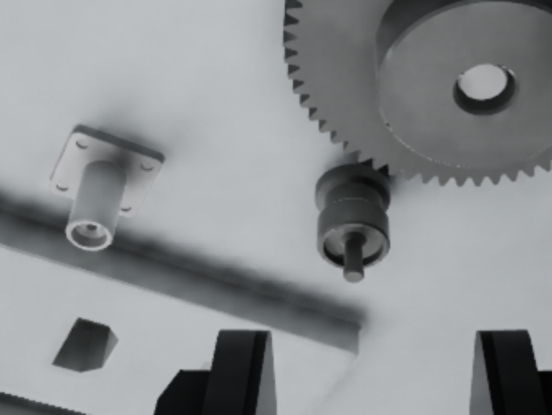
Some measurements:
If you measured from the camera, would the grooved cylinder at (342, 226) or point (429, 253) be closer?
grooved cylinder at (342, 226)
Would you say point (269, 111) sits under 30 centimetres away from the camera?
yes
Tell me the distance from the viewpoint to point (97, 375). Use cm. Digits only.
22.7
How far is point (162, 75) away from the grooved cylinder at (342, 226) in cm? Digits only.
4.2
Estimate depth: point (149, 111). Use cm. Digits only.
18.1
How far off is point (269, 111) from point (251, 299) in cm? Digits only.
5.1
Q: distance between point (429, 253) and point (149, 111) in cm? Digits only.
6.6
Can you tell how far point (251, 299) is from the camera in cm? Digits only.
21.5
